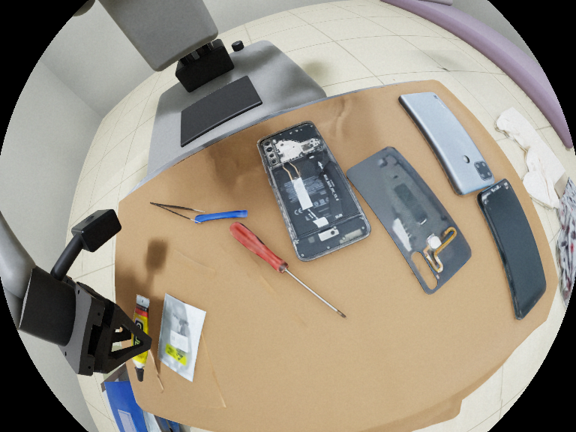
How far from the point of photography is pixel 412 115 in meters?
0.208

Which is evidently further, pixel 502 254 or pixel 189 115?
pixel 189 115

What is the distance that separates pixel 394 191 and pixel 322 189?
2.94 inches

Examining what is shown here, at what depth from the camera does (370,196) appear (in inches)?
7.54

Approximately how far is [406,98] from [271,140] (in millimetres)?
199

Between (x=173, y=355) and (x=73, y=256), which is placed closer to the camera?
(x=73, y=256)

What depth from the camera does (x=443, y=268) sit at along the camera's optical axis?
0.150 m

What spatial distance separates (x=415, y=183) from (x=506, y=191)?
140mm

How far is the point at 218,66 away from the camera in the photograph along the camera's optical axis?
437 millimetres

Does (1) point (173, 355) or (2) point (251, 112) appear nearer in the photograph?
(1) point (173, 355)

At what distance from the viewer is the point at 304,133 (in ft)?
0.753

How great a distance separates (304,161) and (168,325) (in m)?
0.255

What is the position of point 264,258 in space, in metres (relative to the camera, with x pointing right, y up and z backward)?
(-0.022, -0.040, -0.187)

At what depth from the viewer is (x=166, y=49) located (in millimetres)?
262

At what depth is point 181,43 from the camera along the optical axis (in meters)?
0.266

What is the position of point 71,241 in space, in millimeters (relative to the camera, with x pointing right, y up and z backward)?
(-182, -22, -99)

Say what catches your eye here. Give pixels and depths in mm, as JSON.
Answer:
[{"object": "dark grey phone back cover", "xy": [380, 188], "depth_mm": 192}, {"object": "grey blue smartphone", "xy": [439, 130], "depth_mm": 189}, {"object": "black opened smartphone", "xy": [309, 167], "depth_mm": 212}, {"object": "white cloth", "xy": [498, 123], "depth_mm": 392}, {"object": "black phone", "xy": [503, 205], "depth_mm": 140}, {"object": "silver packet", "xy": [186, 317], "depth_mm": 191}]

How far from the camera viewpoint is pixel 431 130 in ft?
0.625
